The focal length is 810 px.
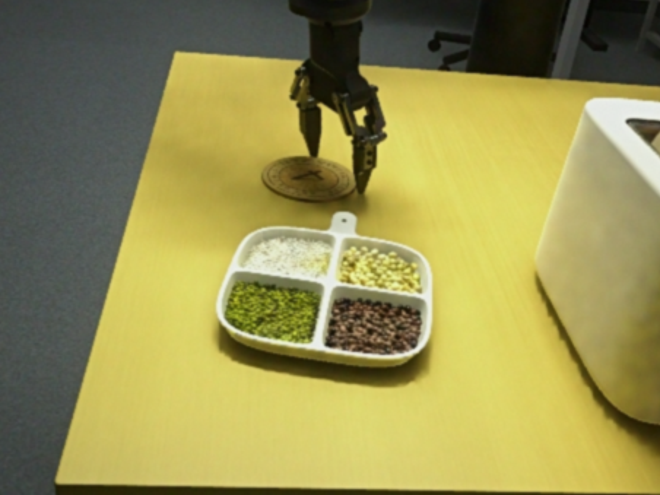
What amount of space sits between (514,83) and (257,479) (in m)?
0.847

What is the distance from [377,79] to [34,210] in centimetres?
137.2

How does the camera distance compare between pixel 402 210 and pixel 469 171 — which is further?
pixel 469 171

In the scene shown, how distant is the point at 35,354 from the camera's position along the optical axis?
1695 millimetres

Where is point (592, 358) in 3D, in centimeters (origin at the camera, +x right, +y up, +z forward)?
(19.3, -8.2, 59.5)

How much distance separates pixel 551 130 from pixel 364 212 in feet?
1.193

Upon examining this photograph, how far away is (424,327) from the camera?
0.624 m

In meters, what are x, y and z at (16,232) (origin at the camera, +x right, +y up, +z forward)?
(-0.813, 0.038, 2.088)

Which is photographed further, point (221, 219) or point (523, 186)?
point (523, 186)

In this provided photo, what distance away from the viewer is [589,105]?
64.6 centimetres

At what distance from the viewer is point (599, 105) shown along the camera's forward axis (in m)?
0.645

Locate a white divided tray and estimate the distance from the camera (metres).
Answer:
(329, 286), 0.649 metres

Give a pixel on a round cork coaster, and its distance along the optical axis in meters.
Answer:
(281,177), 0.839 meters

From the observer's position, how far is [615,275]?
56.9 cm

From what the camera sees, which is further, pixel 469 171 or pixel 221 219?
pixel 469 171

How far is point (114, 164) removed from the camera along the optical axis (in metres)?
2.474

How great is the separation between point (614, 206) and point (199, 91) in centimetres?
61.1

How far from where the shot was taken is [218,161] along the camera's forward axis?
2.845 ft

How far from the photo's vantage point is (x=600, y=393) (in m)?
0.600
